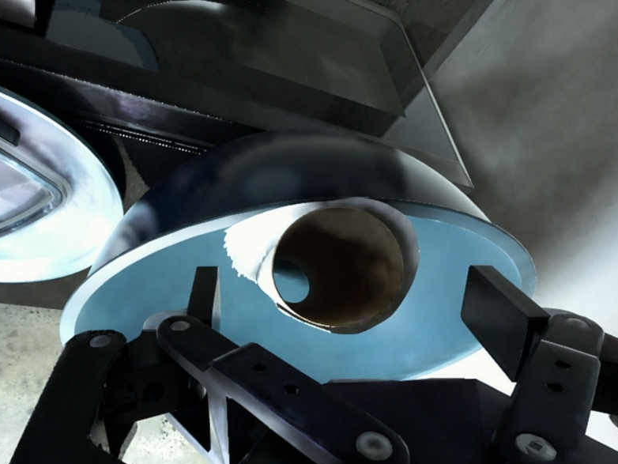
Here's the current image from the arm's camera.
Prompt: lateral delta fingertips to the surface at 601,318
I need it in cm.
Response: right: 20.2 centimeters

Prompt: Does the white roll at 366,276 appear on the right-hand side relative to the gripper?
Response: yep

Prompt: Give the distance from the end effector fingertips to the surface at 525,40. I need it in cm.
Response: 36.1 centimeters

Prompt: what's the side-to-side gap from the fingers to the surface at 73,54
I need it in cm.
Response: left: 13.7 centimeters

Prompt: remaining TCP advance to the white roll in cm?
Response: 3.1 centimeters

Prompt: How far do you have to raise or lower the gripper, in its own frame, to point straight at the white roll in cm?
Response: down: 1.5 centimeters

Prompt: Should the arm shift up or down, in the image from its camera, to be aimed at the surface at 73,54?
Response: up

